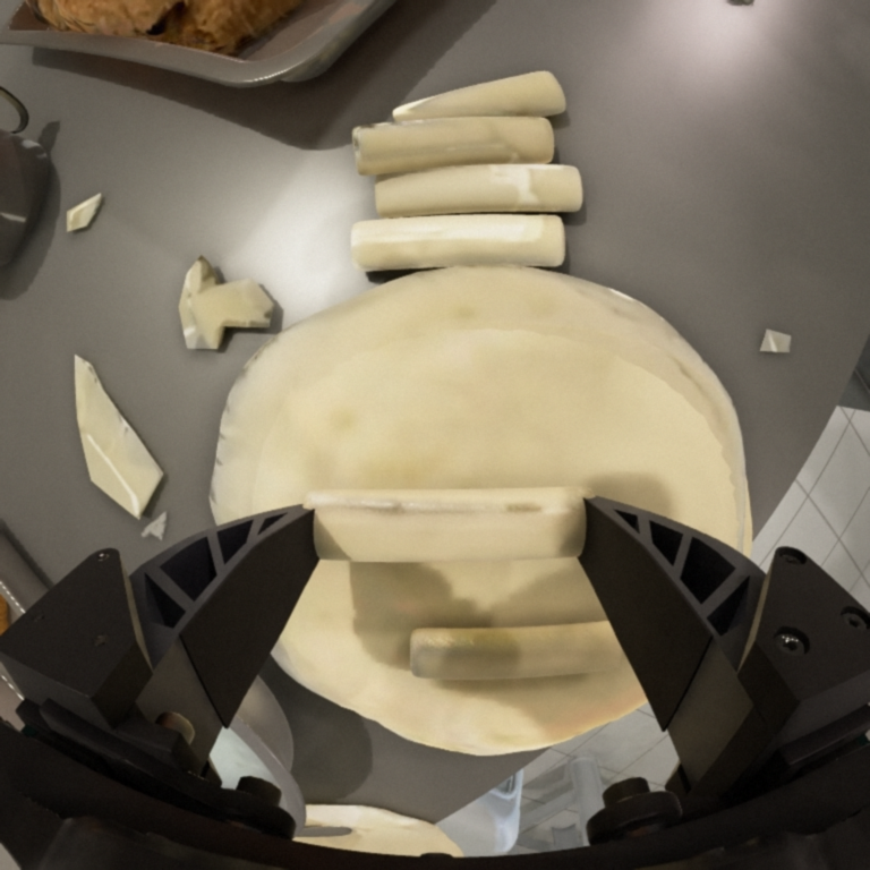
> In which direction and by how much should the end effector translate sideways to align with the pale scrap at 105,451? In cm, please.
Left: 18.0 cm.
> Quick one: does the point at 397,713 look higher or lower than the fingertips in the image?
Lower.
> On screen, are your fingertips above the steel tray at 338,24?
No.
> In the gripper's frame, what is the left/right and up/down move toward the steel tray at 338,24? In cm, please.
Left: 4.2 cm / up: 17.3 cm.
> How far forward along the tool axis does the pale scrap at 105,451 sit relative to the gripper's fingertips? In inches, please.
2.2 in.
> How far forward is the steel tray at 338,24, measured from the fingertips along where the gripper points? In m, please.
0.040 m.
